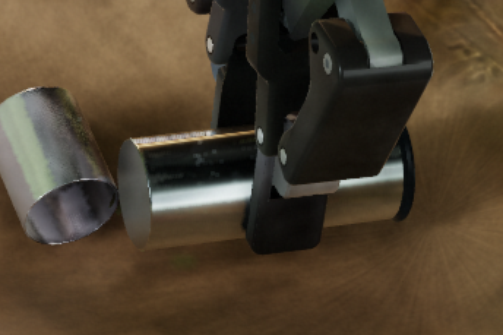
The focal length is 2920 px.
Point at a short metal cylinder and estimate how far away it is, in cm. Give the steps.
Location: (54, 186)
Opposite edges: (17, 92), (83, 237)
Apparent span = sqrt((83 - 17)^2 + (237 - 92)^2) = 159 px
Physical span ≈ 4.7 cm
Depth = focal length * physical span / apparent span = 2920 * 4.7 / 159 = 86.3 cm
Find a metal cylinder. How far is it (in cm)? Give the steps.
Location: (155, 211)
Opposite edges: (183, 131), (197, 243)
Apparent span = sqrt((197 - 183)^2 + (243 - 131)^2) = 113 px
Physical span ≈ 3.3 cm
Depth = focal length * physical span / apparent span = 2920 * 3.3 / 113 = 85.3 cm
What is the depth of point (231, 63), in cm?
84.4
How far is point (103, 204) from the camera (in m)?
0.870
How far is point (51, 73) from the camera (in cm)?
90.1
